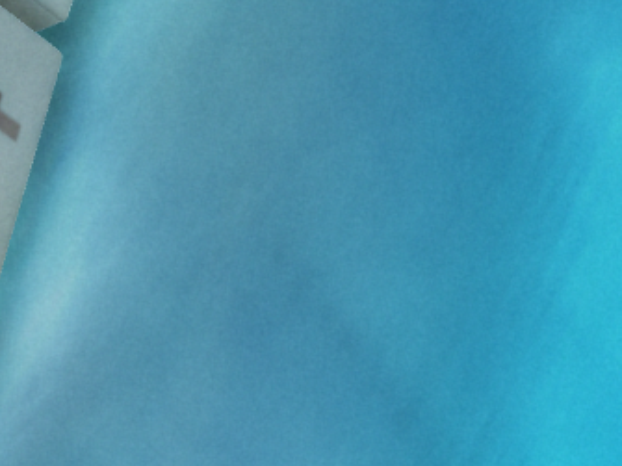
Range to the spot at (375,247), in m? Reply in plain English.
Answer: From where the picture was taken, the spot at (375,247) is about 0.809 meters away.
Range to the spot at (323,323), in m? Reply in plain English.
Answer: From where the picture was taken, the spot at (323,323) is about 0.807 meters away.
Range to the spot at (596,398), in m? Reply in plain English.
Answer: From where the picture was taken, the spot at (596,398) is about 0.759 meters away.
Range to the spot at (23,260), in m? Reply in plain English.
Answer: From where the picture was taken, the spot at (23,260) is about 0.868 meters away.
Range to the spot at (201,221), in m? Reply in plain English.
Answer: From where the picture was taken, the spot at (201,221) is about 0.840 meters away.
Range to the spot at (537,36), in m? Reply in plain English.
Answer: From where the picture was taken, the spot at (537,36) is about 0.812 meters away.
Where along the depth axis is the spot at (216,305), counting from the camera, in m? Reply in plain English.
Answer: The z-distance from the camera to the spot at (216,305) is 0.826 meters.
